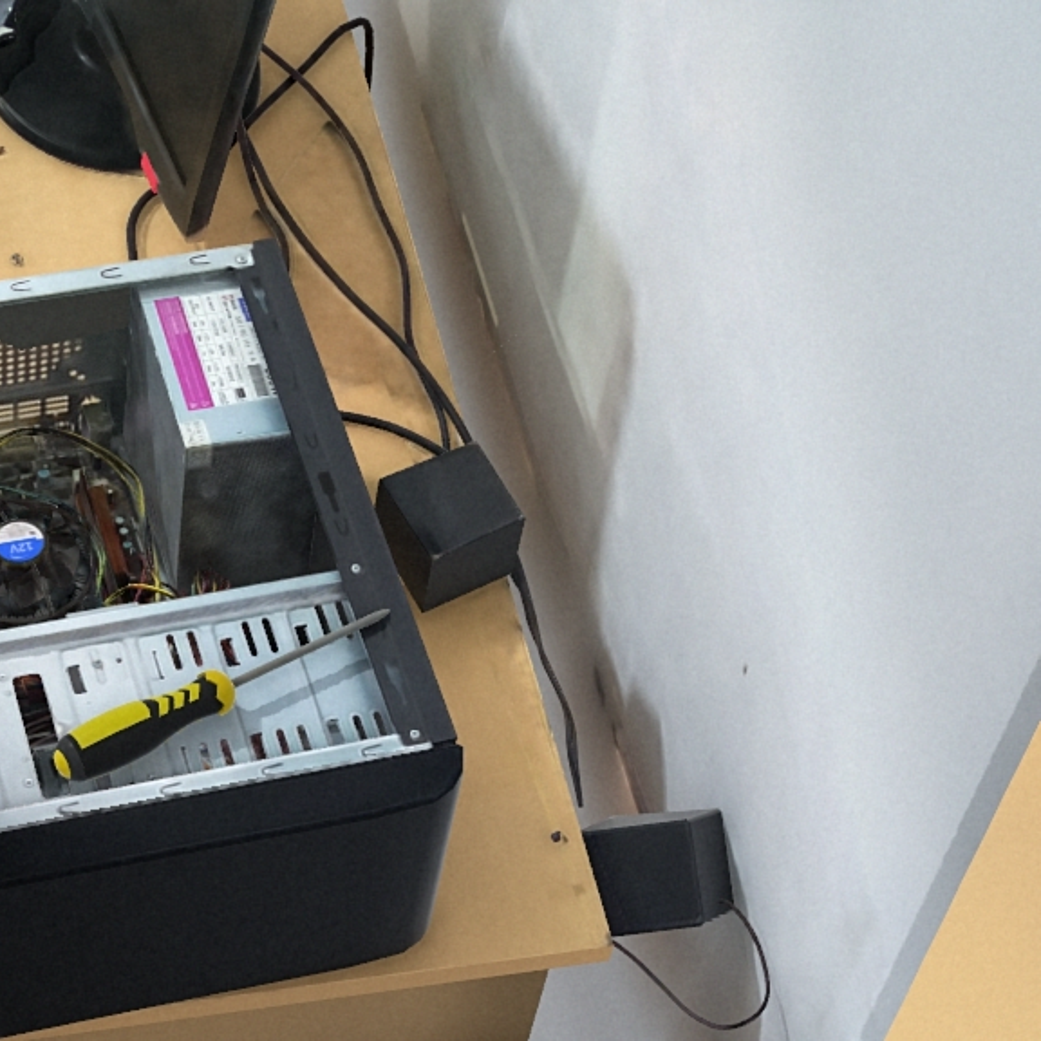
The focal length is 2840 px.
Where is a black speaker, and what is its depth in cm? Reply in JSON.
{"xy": [447, 506], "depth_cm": 177.9}
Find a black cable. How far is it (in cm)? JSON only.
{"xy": [382, 324], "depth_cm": 193.5}
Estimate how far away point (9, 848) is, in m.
1.467
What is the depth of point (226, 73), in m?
1.787
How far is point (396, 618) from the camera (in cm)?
157.8
